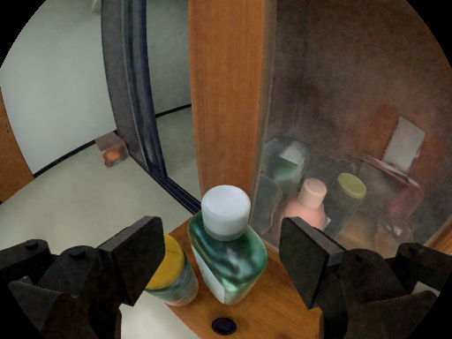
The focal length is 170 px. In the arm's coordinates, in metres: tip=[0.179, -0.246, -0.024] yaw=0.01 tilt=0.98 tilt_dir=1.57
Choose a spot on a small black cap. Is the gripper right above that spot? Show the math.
Small black cap: at (220, 327)
Where the gripper would land: (222, 280)
Gap right in the image: about -0.003 m
Gap up in the image: about -0.037 m
Image right, in the arm's axes = (cos(yaw), sin(yaw)) = (cos(0.01), sin(0.01)) = (1.000, 0.010)
Image up, in the arm's axes = (-sin(yaw), cos(yaw)) = (-0.010, 1.000)
Move = gap right * image right + gap up * image up = -0.003 * (1.000, 0.010) + (-0.037) * (-0.010, 1.000) = (-0.003, -0.037) m
Goal = tip + move = (0.179, -0.246) + (-0.003, -0.037) = (0.176, -0.283) m
Distance to move = sqrt((-0.003)^2 + (-0.037)^2) = 0.037 m
Lined up (within 0.02 m)? 0.037 >= 0.02, so no
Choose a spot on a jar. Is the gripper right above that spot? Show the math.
Jar: at (178, 297)
Where the gripper would land: (222, 280)
Gap right in the image: about -0.052 m
Gap up in the image: about -0.003 m
Image right, in the arm's axes = (cos(yaw), sin(yaw)) = (cos(0.01), sin(0.01)) = (1.000, 0.010)
Image up, in the arm's axes = (-sin(yaw), cos(yaw)) = (-0.010, 1.000)
Move = gap right * image right + gap up * image up = -0.052 * (1.000, 0.010) + (-0.003) * (-0.010, 1.000) = (-0.052, -0.004) m
Goal = tip + move = (0.179, -0.246) + (-0.052, -0.004) = (0.127, -0.250) m
Distance to move = sqrt((-0.052)^2 + (-0.004)^2) = 0.052 m
Lined up (within 0.02 m)? 0.052 >= 0.02, so no
